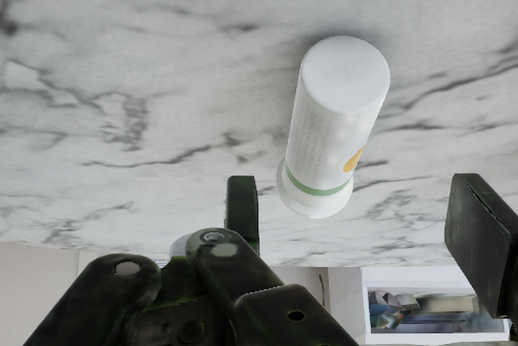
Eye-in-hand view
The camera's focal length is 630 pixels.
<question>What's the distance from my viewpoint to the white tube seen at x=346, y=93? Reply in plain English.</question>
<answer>That's 194 millimetres.</answer>
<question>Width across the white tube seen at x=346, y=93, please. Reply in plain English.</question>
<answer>Probably around 28 millimetres.</answer>
